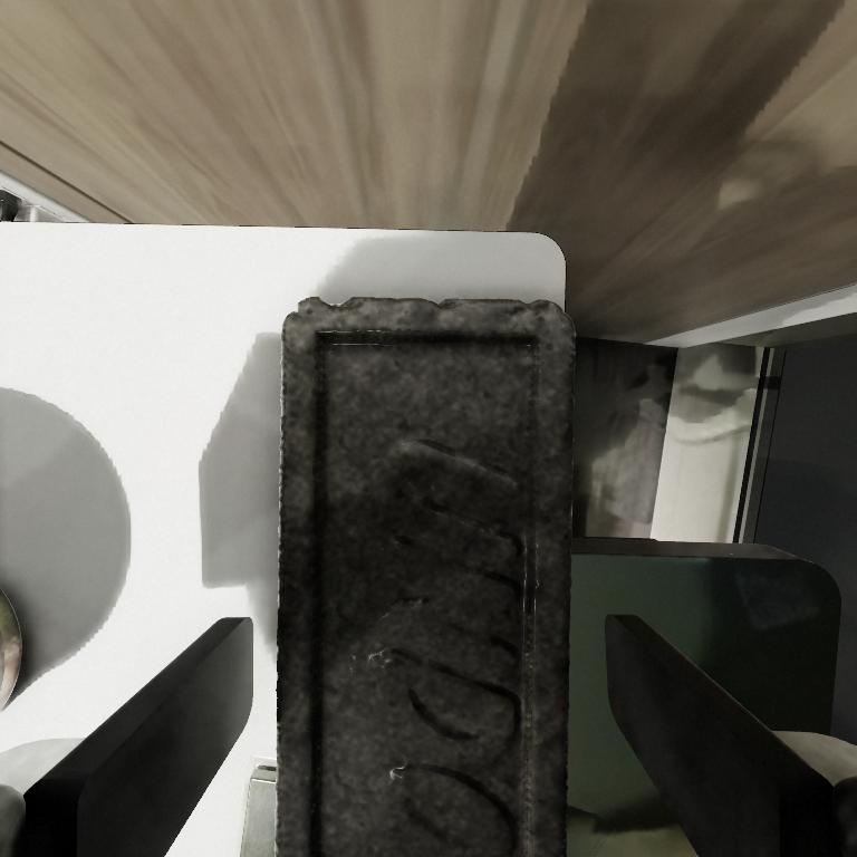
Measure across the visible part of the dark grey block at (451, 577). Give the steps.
True size: about 4.9 cm
Endpoints: (277, 576), (571, 579)
Apparent size = sqrt((571 - 277)^2 + (579 - 576)^2) = 294 px
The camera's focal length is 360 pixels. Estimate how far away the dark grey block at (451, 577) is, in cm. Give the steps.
Depth = focal length * true size / apparent size = 360 * 4.9 / 294 = 6.0 cm
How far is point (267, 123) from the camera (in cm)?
27.2
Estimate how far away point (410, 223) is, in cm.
40.3
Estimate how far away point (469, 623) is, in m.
0.061
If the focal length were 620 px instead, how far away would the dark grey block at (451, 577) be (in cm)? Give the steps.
Depth = focal length * true size / apparent size = 620 * 4.9 / 294 = 10.3 cm
